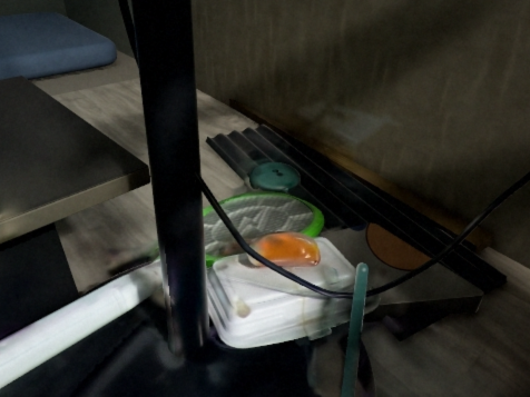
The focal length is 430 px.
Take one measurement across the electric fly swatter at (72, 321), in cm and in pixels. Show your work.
True size ≈ 4.0 cm
Edge pixels: (64, 305), (82, 339)
Apparent size = √((82 − 64)² + (339 − 305)²) = 38 px
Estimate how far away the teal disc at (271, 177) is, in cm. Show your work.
True size ≈ 9.3 cm
Edge pixels: (249, 177), (300, 177)
Apparent size = 300 − 249 = 51 px
Depth = focal length × true size ÷ apparent size = 430 × 9.3 ÷ 51 = 78.4 cm
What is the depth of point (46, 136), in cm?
43.2
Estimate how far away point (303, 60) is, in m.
0.865
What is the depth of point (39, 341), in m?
0.416
